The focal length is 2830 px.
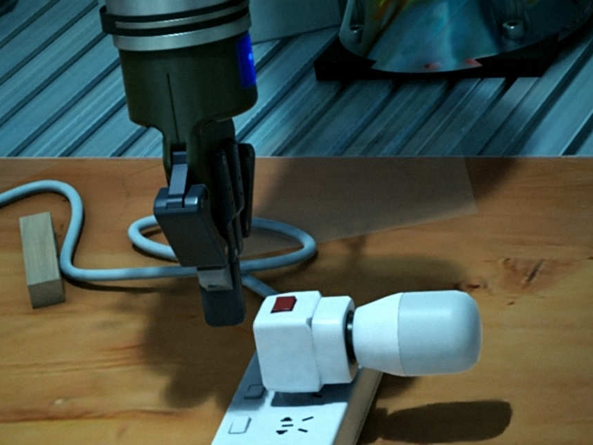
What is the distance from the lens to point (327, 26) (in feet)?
7.579

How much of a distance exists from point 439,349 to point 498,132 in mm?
480

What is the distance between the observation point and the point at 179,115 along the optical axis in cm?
158.3

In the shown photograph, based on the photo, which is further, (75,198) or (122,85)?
(122,85)

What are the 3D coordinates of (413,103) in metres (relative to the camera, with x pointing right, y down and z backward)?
(0.088, -0.089, -2.127)

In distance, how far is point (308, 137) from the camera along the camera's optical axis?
2102mm

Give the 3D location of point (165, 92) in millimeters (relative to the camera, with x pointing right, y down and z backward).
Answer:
(-73, -73, -1581)

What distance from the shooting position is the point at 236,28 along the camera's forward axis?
5.197 feet

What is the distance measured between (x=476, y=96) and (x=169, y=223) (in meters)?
0.583

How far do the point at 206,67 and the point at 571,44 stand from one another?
66.2 centimetres

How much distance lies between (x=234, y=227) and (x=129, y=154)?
0.506m

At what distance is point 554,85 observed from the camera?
2.112 meters

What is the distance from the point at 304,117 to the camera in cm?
214.1

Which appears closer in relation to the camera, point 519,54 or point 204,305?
point 204,305

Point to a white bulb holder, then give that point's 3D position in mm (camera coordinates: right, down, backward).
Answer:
(295,366), at (0, 82, -1619)

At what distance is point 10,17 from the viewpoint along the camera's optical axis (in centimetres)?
248.1

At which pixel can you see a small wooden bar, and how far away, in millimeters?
[49, 281], 1889 millimeters

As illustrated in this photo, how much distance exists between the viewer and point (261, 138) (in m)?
2.116
